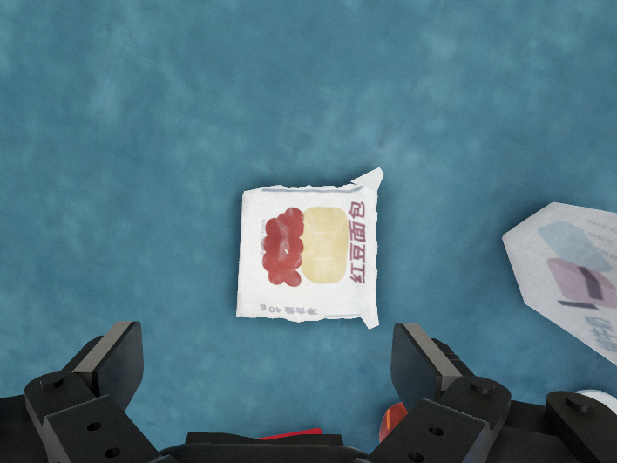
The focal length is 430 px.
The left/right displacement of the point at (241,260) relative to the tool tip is 18 mm to the left.
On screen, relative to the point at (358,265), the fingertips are lower.
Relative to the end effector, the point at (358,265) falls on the right.
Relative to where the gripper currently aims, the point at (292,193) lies 15 mm to the right and 39 mm up.
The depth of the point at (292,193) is 275 mm.
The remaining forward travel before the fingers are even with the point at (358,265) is 133 mm.
